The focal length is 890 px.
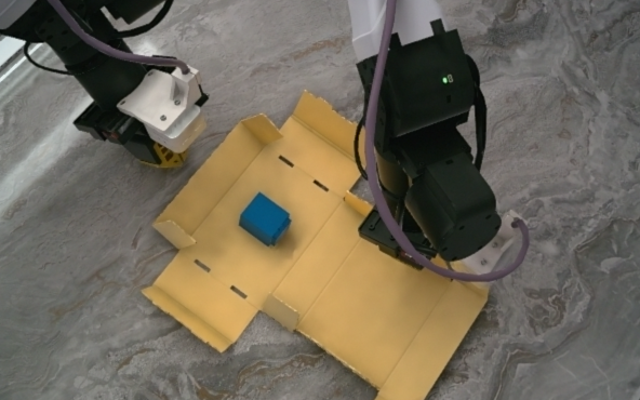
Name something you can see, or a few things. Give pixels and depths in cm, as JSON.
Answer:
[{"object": "yellow unfolded box", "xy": [317, 254], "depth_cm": 90.2}, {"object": "small blue block", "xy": [268, 222], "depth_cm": 87.3}]

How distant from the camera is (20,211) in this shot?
34.39 inches

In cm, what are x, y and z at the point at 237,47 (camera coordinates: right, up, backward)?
(-9.1, 16.9, -98.0)

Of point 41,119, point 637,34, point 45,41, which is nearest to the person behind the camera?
point 45,41

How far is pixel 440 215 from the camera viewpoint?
0.688m

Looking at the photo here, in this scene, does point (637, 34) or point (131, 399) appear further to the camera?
point (637, 34)

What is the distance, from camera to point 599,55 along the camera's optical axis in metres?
1.055

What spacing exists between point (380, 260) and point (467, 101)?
0.880ft

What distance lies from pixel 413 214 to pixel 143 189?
31.6cm

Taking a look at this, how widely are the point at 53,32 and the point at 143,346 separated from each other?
0.999 ft

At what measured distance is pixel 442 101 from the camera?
2.210 ft

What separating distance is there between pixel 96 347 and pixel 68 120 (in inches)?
9.45

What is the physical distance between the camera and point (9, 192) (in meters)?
0.878

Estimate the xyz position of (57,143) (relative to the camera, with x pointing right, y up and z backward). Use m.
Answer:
(-0.267, 0.058, -0.906)

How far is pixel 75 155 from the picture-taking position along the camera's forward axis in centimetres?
90.4

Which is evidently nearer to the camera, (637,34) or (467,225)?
(467,225)

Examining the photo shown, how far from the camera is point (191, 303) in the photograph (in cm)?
86.5

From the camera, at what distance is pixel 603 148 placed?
100.9 cm
